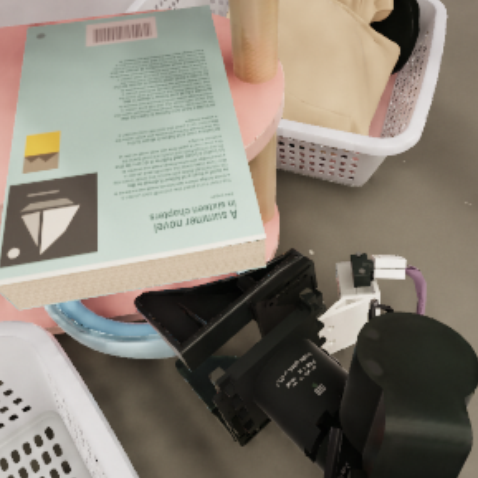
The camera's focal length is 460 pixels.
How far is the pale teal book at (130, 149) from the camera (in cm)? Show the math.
True span ≈ 12.5 cm
Opposite edges: (8, 171), (239, 131)
Apparent span = √((239 - 8)² + (171 - 131)²) = 234 px
Distance from the camera = focal length · true span / apparent span = 460 · 12.5 / 234 = 24.6 cm
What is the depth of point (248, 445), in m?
0.370
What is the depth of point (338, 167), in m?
0.479
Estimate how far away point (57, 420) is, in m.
0.378
